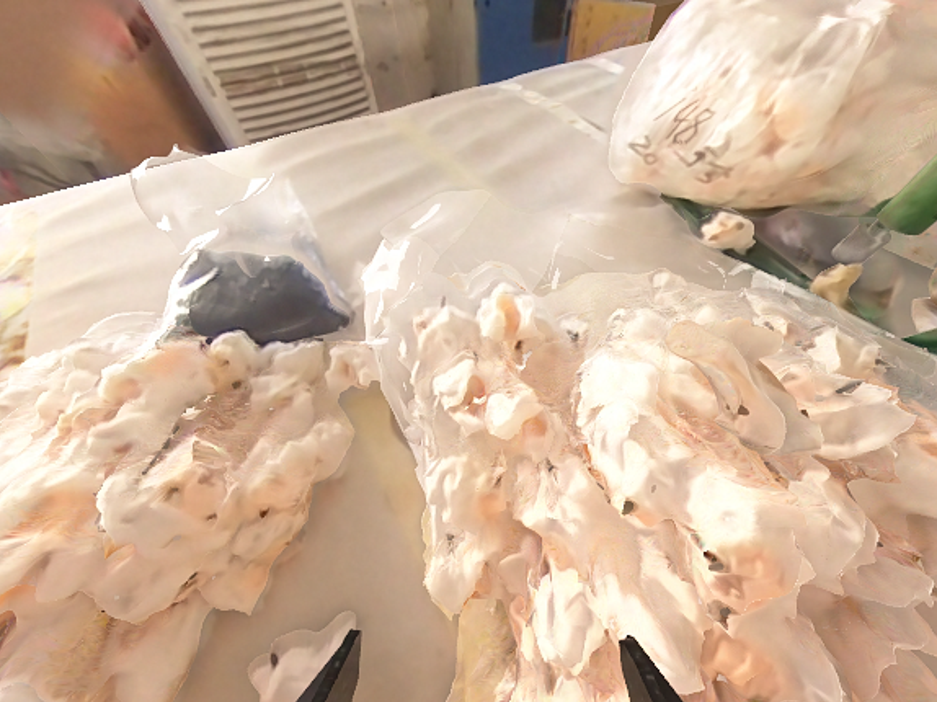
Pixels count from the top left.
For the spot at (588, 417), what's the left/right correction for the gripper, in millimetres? 58 millimetres right
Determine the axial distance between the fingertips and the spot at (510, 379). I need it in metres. 0.176 metres
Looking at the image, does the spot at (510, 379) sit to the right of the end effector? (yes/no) yes
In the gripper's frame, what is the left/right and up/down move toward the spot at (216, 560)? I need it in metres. 0.193 metres left / 0.092 metres down
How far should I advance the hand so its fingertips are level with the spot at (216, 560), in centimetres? 12.9 centimetres
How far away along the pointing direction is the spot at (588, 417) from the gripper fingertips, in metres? 0.129 metres
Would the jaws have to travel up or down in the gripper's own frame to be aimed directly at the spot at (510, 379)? up
